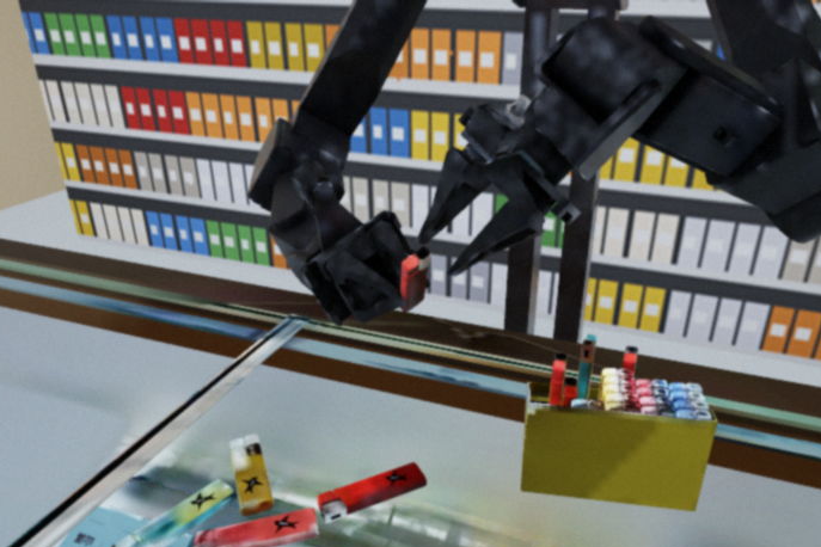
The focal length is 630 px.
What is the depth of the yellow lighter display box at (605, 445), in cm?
44.0
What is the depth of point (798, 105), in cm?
51.2
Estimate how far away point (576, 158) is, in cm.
42.5
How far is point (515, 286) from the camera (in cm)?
114.8
